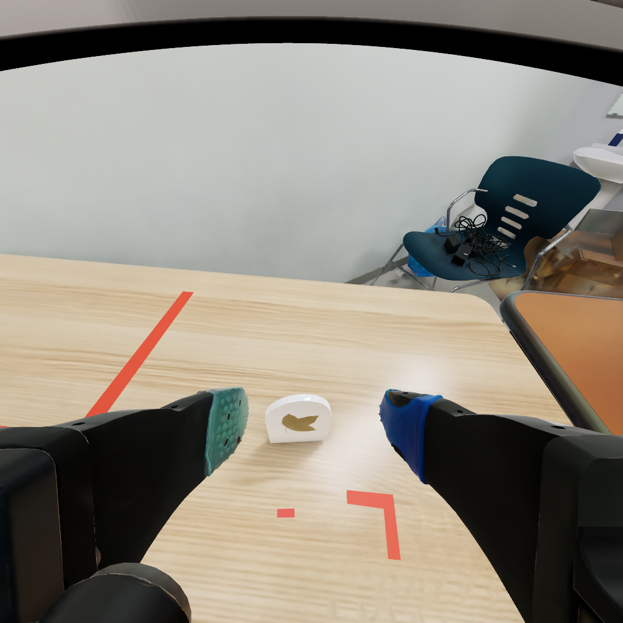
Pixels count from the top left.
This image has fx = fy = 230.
Relative to the gripper, the spot at pixel (355, 609) is on the right.
Moving straight along its axis, the tool tip reaches the level of the white card after 3.7 inches.
Seen from the hand camera, aiming at the white card calls for a shift down.
